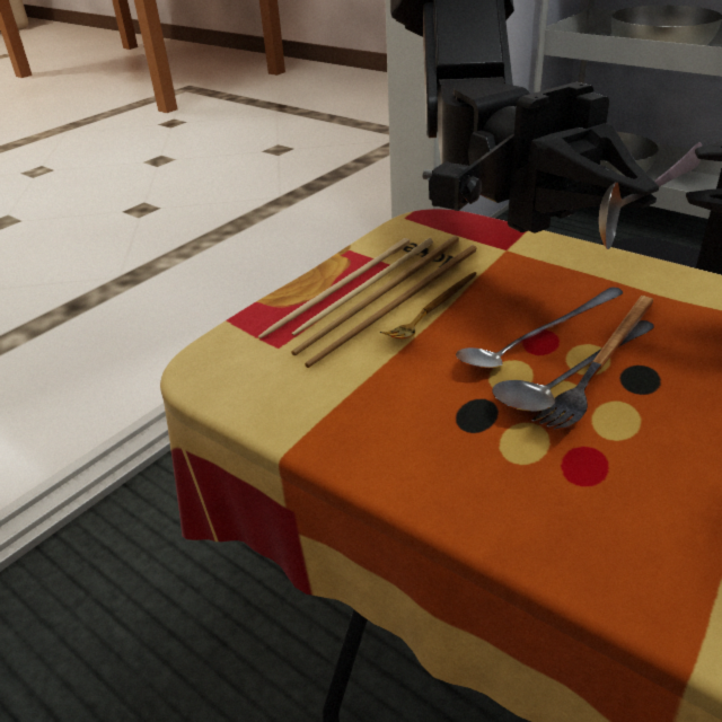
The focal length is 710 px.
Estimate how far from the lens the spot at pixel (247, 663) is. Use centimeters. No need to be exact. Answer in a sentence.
In this image, the depth of the spot at pixel (247, 663) is roughly 94 centimetres.

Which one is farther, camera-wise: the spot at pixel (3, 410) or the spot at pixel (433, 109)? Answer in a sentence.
In terms of distance to the camera, between the spot at pixel (3, 410) and the spot at pixel (433, 109) the larger belongs to the spot at pixel (3, 410).

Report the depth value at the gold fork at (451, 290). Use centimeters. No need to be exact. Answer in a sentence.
The distance from the camera to the gold fork at (451, 290) is 64 centimetres.

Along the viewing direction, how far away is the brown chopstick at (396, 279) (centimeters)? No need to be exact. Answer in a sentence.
The image puts the brown chopstick at (396, 279) at a depth of 66 centimetres.

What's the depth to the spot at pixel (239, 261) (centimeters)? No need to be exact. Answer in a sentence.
Seen from the camera, the spot at pixel (239, 261) lies at a depth of 187 centimetres.

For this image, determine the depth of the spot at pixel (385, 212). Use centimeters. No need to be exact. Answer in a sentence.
Measured from the camera, the spot at pixel (385, 212) is 206 centimetres away.

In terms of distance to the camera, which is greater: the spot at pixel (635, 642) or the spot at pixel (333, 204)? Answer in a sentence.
Looking at the spot at pixel (635, 642) and the spot at pixel (333, 204), the one further back is the spot at pixel (333, 204).

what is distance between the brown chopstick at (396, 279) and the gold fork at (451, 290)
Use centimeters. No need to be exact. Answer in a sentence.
The vector from the brown chopstick at (396, 279) to the gold fork at (451, 290) has a length of 6 centimetres.

